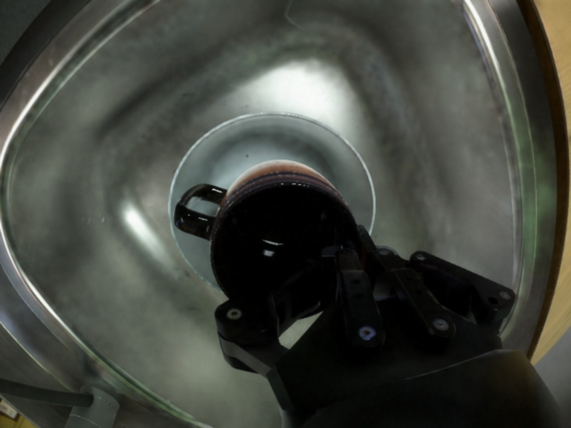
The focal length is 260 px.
1. Guess how far point column 540, row 169 is from the lens.
Approx. 13.3 cm
2. Guess how far the faucet at column 71, row 396 is from the lens.
Approx. 12.8 cm
3. Guess how far point column 273, row 326 is from the lens.
Approx. 8.0 cm
4. Guess how far point column 383, row 51 is from the lens.
Approx. 19.8 cm
5. Guess how far point column 329, row 296 is from the lens.
Approx. 12.4 cm
6. Guess how far point column 56, row 164 is from the lens.
Approx. 14.8 cm
